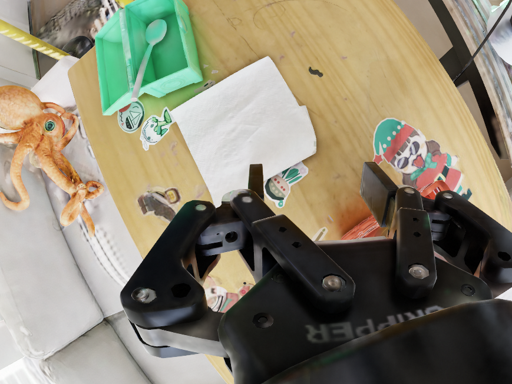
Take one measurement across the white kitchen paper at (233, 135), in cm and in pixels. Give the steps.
True span ≈ 15.2 cm
Edge pixels: (193, 158), (296, 101)
Apparent span = √((296 − 193)² + (158 − 101)²) = 118 px
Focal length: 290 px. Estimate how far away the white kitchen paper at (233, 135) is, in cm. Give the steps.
Distance = focal length × true span / apparent span = 290 × 15.2 / 118 = 37.4 cm
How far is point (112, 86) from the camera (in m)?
0.387
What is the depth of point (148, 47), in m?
0.361
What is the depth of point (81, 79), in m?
0.418
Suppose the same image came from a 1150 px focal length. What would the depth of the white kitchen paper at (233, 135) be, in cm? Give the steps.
Distance = focal length × true span / apparent span = 1150 × 15.2 / 118 = 148.1 cm
